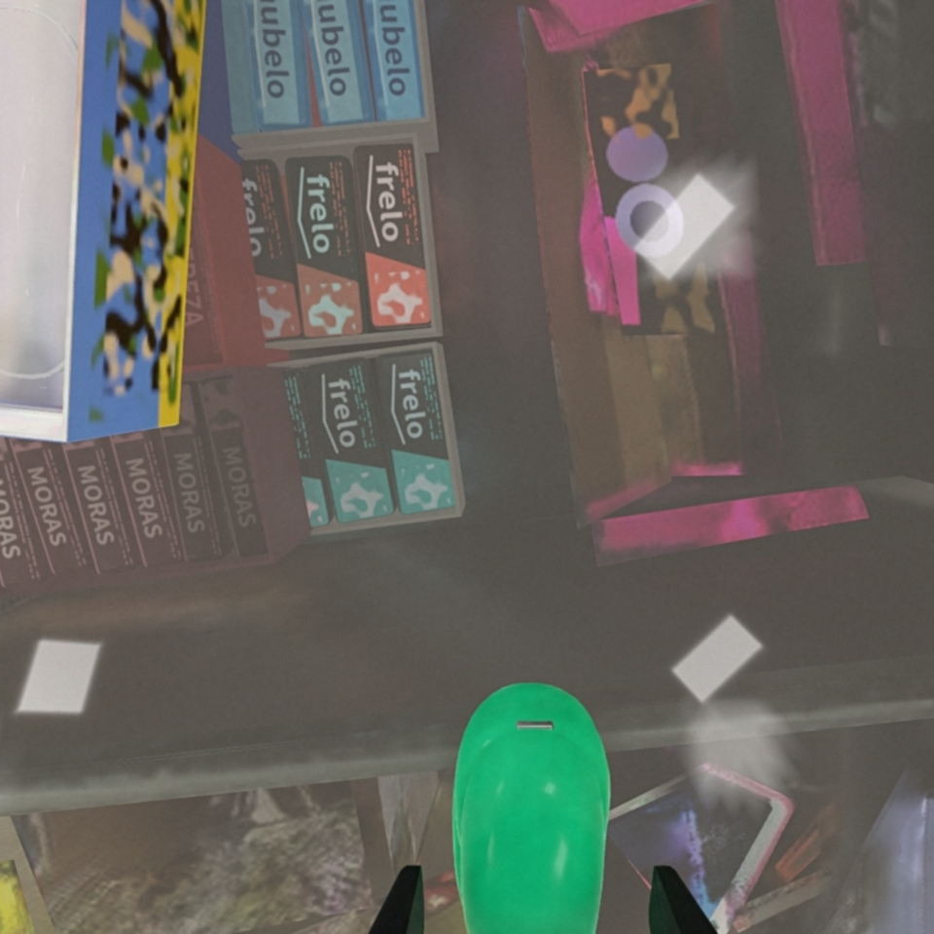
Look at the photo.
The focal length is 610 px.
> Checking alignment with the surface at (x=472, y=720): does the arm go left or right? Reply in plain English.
From the hand's current position, the surface at (x=472, y=720) is to the left.
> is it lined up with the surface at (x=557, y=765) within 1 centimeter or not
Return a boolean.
false
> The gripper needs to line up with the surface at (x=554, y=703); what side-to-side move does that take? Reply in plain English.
I need to move sideways to line up with the surface at (x=554, y=703), and the move is 0.4 centimeters right.
